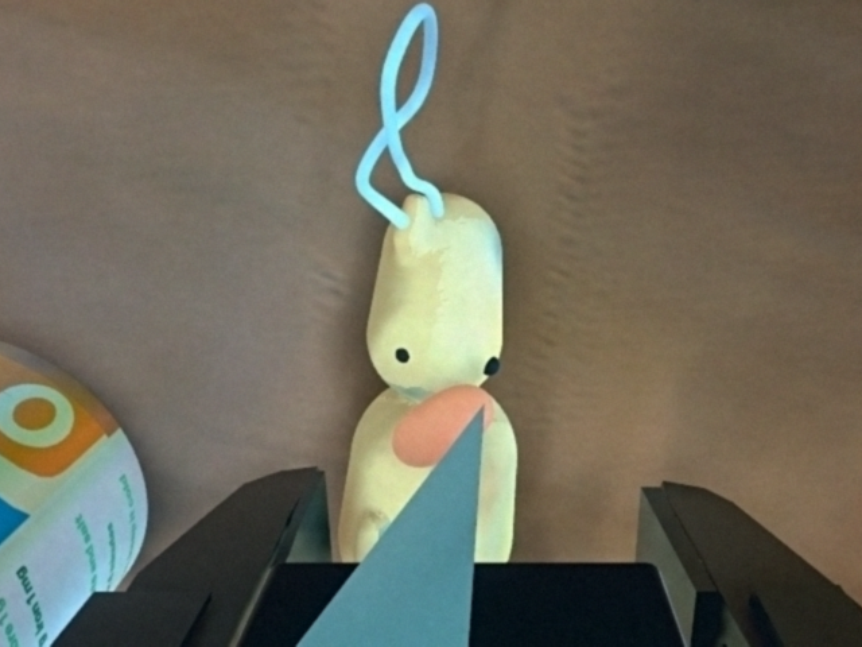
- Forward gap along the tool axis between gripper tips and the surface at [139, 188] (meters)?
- About 0.016 meters.
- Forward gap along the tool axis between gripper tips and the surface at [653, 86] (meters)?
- About 0.016 meters.
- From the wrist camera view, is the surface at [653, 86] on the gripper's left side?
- No.
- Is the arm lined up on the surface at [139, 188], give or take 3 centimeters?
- No.
